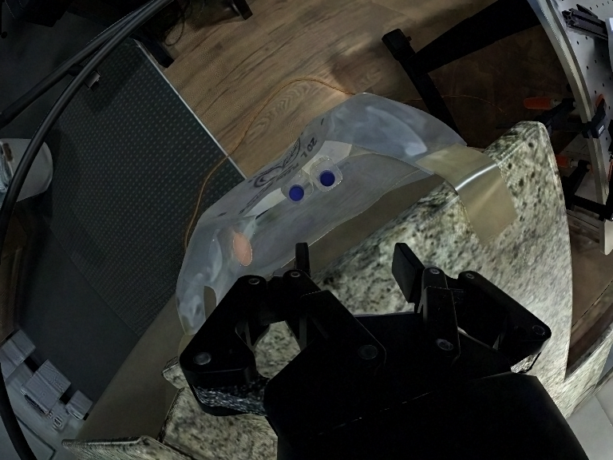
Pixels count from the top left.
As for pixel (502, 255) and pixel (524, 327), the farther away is pixel (502, 255).
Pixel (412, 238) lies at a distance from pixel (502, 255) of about 102 millimeters.
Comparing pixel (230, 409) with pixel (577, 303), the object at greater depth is pixel (577, 303).
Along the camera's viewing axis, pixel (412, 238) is 193 millimeters out.
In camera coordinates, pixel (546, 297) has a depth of 217 millimeters.
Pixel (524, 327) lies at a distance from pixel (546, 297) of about 252 millimeters.
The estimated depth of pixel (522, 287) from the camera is 211 millimeters.
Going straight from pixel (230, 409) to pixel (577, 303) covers 819 millimeters.
